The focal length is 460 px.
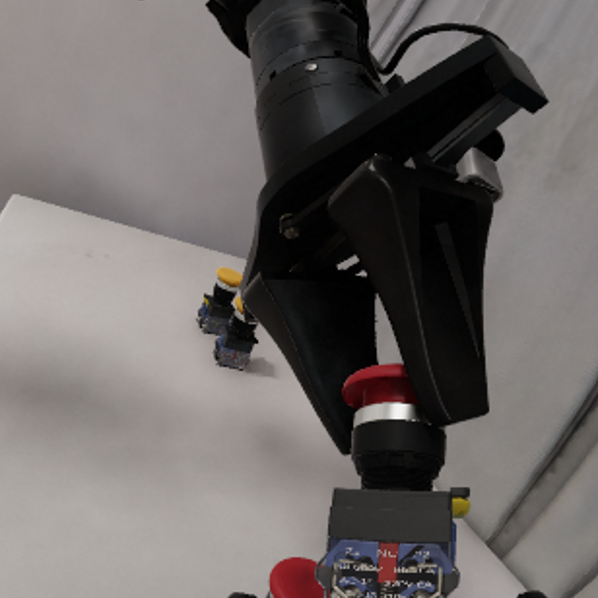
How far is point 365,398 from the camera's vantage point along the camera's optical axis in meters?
0.138

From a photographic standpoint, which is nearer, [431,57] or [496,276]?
[496,276]

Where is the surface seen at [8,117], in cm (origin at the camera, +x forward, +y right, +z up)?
(58.7, -46.9, 27.7)

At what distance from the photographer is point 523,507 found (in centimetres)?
36.5

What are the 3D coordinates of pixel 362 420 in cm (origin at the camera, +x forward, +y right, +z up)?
(13.1, 1.8, -3.6)

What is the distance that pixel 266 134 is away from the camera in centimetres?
16.8

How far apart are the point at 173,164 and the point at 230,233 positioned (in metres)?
0.176

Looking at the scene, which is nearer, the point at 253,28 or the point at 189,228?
the point at 253,28

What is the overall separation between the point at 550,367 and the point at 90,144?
28.22 inches

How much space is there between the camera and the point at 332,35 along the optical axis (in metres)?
0.169

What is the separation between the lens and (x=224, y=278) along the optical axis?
527mm

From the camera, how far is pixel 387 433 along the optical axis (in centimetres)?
12.2

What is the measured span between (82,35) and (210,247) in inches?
17.59

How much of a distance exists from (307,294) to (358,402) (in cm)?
4.5

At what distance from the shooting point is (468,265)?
13.6 cm

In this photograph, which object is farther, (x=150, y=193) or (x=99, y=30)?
(x=150, y=193)

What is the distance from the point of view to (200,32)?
0.647m
